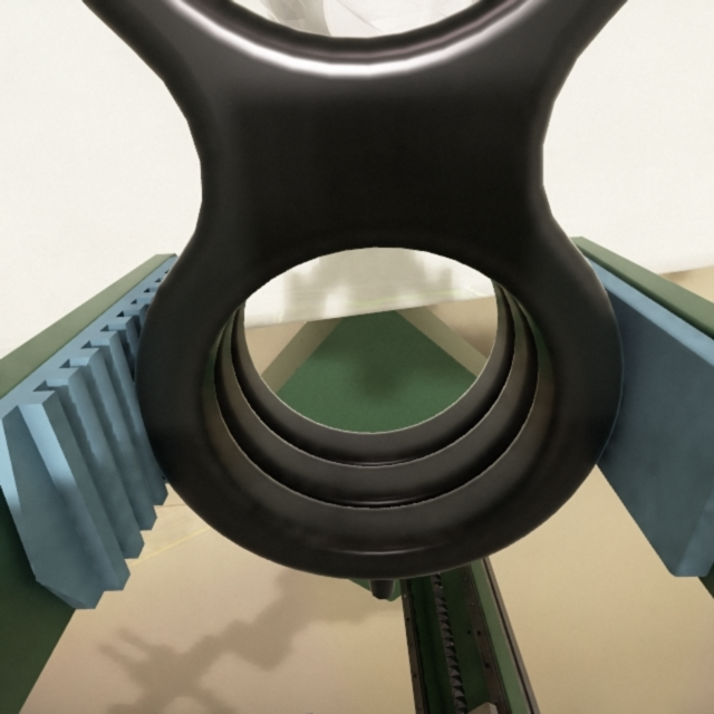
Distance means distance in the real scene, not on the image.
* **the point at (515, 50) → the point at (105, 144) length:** 20.0cm
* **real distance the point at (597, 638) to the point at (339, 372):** 143.4cm
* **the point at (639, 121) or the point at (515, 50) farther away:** the point at (639, 121)
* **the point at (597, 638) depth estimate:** 152.0cm
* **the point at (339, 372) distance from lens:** 75.1cm
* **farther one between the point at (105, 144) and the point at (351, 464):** the point at (105, 144)
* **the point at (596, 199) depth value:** 20.5cm
